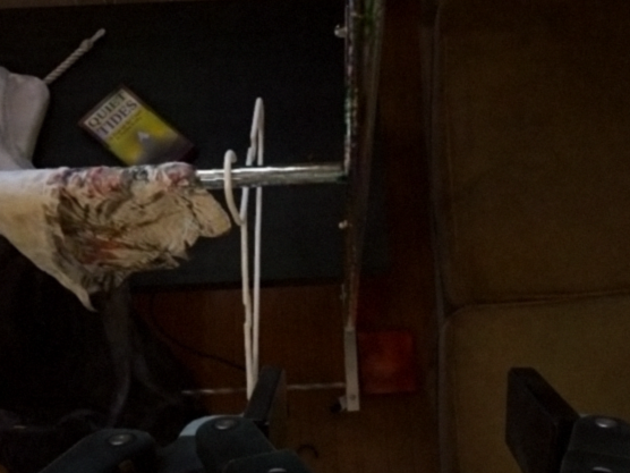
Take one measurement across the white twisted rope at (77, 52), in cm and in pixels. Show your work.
True size ≈ 14.5 cm
Edge pixels: (45, 84), (103, 29)
Size in pixels = √((103 - 45)² + (84 - 29)²) = 80 px
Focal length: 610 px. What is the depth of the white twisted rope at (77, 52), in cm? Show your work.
Depth = focal length · true size / size in pixels = 610 · 14.5 / 80 = 110.6 cm
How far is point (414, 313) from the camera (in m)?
1.453
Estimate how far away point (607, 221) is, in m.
1.024
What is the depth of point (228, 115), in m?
1.081
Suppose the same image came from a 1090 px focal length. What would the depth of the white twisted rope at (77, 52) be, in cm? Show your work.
Depth = focal length · true size / size in pixels = 1090 · 14.5 / 80 = 197.6 cm
